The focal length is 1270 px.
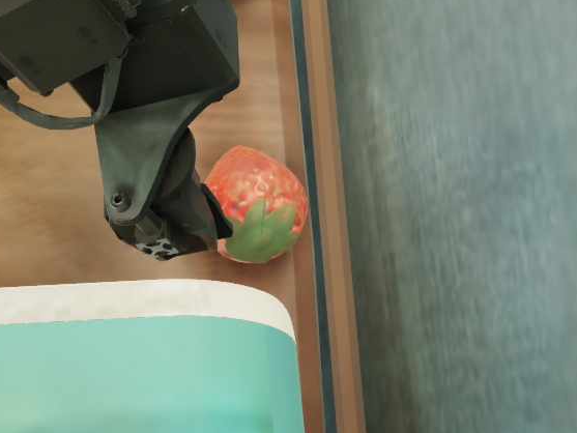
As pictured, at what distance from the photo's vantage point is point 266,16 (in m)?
0.511

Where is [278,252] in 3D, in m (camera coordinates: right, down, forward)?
(-0.004, 0.013, 0.452)

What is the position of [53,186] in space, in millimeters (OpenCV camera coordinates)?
(-88, -11, 473)

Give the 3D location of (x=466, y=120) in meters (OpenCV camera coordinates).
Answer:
(0.061, -0.033, 0.445)

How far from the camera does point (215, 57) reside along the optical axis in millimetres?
354

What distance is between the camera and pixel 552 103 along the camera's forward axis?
39.9 cm

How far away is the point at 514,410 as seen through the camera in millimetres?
411

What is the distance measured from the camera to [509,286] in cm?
41.7

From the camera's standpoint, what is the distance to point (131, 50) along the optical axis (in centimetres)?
34.6

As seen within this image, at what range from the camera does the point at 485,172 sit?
0.433 meters

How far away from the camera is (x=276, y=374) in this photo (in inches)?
12.18

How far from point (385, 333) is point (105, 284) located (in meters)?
0.209

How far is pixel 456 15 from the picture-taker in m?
0.455

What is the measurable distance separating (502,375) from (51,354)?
178mm

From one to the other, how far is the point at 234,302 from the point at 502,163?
147mm

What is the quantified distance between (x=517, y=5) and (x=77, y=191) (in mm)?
173

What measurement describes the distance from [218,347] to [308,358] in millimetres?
162

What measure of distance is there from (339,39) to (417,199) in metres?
0.105
